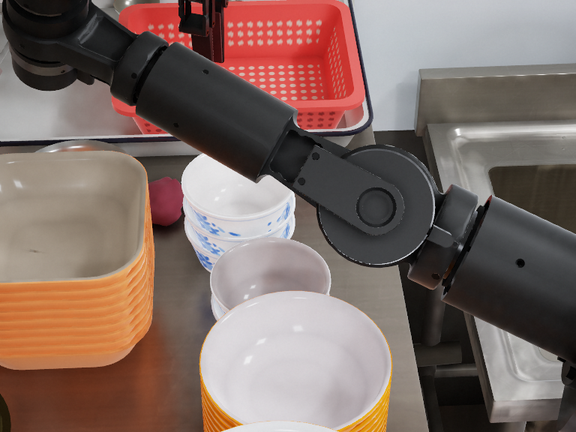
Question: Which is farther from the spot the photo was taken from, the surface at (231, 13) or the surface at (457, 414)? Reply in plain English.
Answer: The surface at (457, 414) is further away.

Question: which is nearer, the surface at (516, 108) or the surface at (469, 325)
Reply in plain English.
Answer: Looks like the surface at (469, 325).

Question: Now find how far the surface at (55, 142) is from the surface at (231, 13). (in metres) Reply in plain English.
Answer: About 0.30 m, straight-line.

